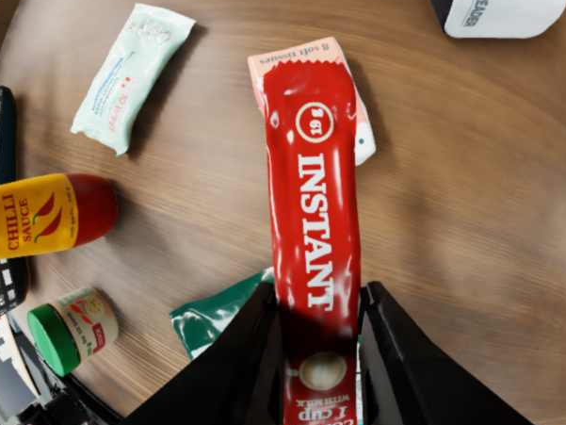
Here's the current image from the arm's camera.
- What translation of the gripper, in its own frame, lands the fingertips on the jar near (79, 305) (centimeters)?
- left by 22.2 cm, then down by 8.9 cm, then forward by 3.6 cm
